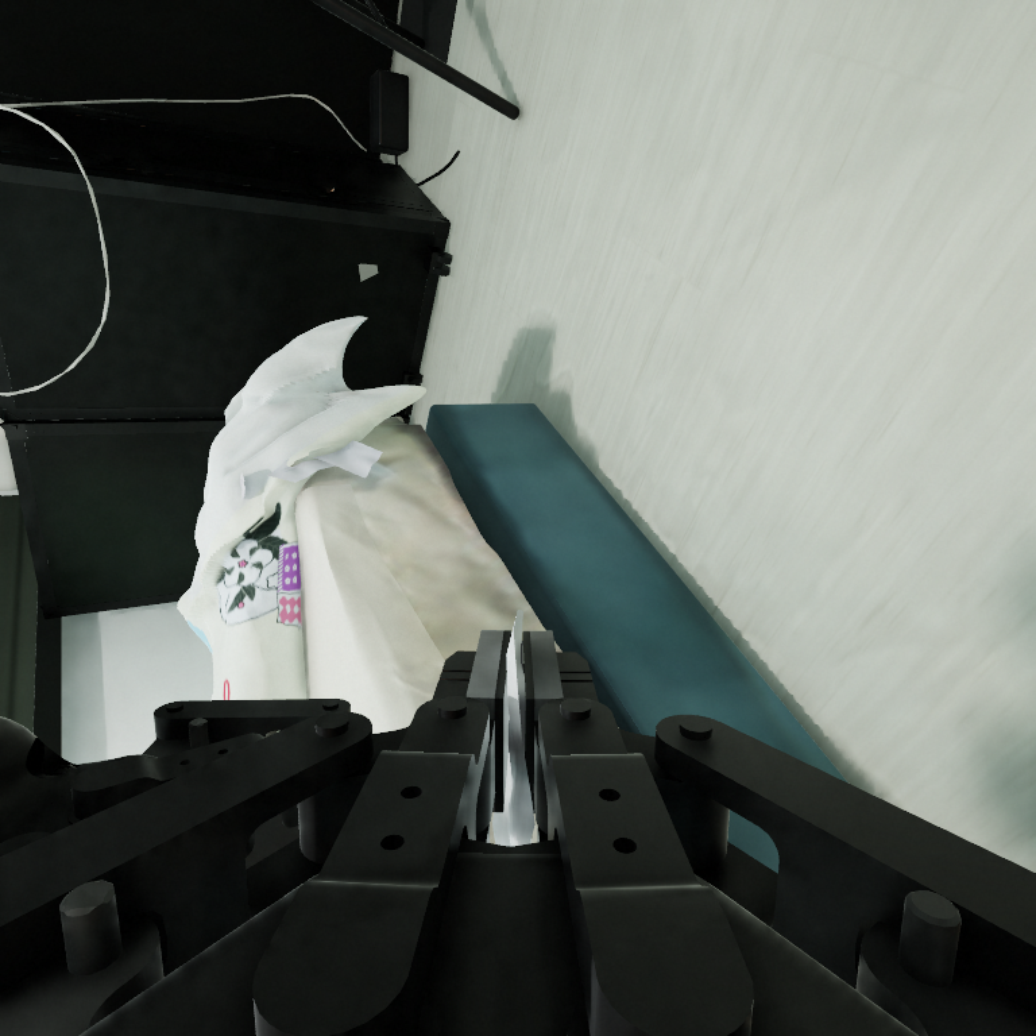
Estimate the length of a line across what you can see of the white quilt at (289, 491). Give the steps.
True size ≈ 52.0 cm
Endpoints: (213, 687), (358, 315)
Apparent size = √((358 - 213)² + (687 - 315)²) = 399 px
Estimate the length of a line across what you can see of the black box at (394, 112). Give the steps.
True size ≈ 9.2 cm
Endpoints: (369, 112), (408, 112)
Apparent size = 408 - 369 = 39 px
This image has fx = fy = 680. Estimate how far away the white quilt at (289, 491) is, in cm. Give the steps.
Depth = focal length · true size / apparent size = 680 · 52.0 / 399 = 88.6 cm
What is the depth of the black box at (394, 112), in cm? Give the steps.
Depth = focal length · true size / apparent size = 680 · 9.2 / 39 = 160.4 cm
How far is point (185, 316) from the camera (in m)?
1.344
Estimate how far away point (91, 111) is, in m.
1.461
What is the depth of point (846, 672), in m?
0.715
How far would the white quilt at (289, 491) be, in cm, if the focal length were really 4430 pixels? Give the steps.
Depth = focal length · true size / apparent size = 4430 · 52.0 / 399 = 577.3 cm
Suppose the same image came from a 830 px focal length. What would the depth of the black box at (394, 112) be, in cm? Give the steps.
Depth = focal length · true size / apparent size = 830 · 9.2 / 39 = 195.8 cm
